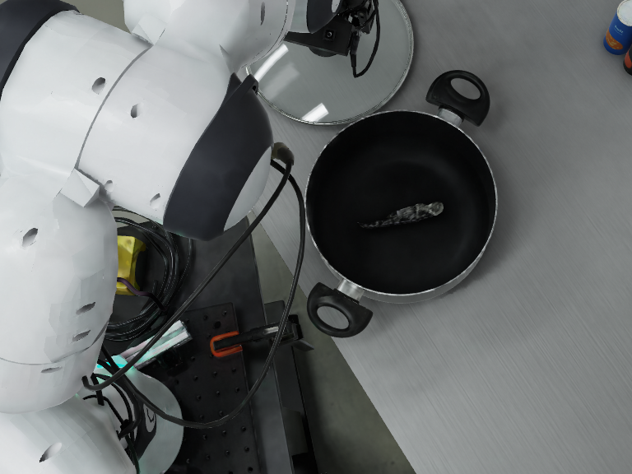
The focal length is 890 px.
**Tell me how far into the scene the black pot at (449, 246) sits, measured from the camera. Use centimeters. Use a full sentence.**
By my estimate, the black pot at (449, 246) is 120cm from the camera.

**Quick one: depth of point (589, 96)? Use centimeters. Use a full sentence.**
Point (589, 96) lies at roughly 124cm from the camera.

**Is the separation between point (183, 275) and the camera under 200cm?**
Yes

